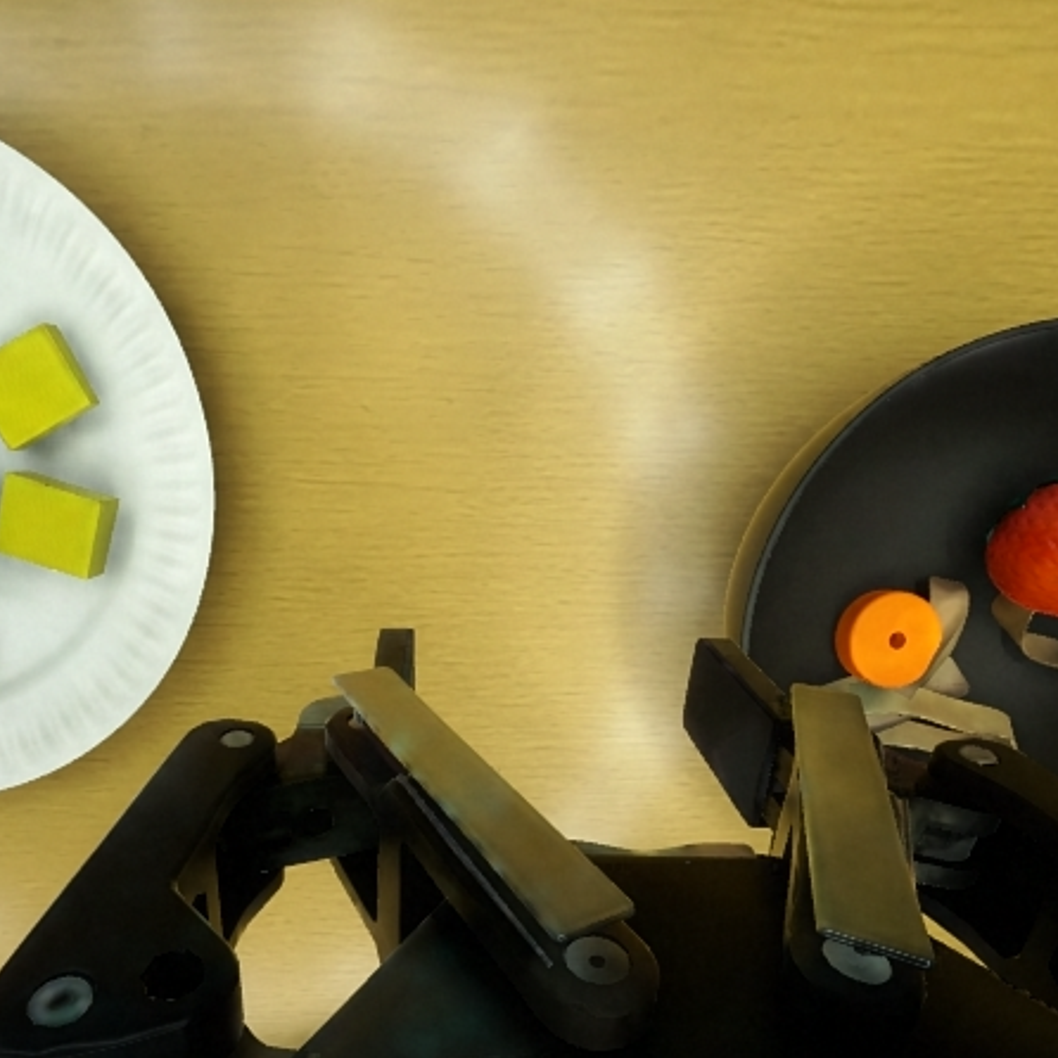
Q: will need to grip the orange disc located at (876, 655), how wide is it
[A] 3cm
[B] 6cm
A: A
